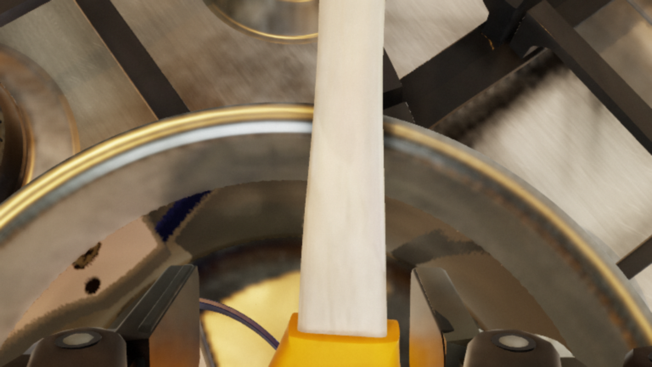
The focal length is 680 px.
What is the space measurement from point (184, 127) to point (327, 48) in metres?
0.038

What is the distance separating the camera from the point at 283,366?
152 mm

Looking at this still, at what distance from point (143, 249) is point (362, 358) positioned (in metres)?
0.086

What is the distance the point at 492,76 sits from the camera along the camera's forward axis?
0.307 meters

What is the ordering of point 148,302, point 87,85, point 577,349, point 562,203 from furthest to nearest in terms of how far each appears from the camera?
point 87,85, point 562,203, point 577,349, point 148,302

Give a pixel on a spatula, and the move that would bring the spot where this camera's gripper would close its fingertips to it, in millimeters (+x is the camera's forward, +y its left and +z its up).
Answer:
(345, 182), offset (7, -8, 26)

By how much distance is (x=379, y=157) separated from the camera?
0.465ft

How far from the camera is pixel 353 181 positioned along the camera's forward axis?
0.143 meters

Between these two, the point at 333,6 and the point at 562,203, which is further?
the point at 562,203

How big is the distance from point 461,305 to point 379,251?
1.48 inches

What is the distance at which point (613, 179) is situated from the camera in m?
0.341

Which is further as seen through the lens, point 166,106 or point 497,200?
point 166,106

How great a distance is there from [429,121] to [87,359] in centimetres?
23.5

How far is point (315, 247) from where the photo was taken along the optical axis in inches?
5.75

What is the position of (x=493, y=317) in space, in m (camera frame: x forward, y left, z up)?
(0.213, -0.053, -0.042)

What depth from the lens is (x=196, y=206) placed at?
0.193 metres

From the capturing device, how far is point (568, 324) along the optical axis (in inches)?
6.50

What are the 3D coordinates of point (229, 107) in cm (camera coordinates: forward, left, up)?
(15.4, 2.2, 1.7)
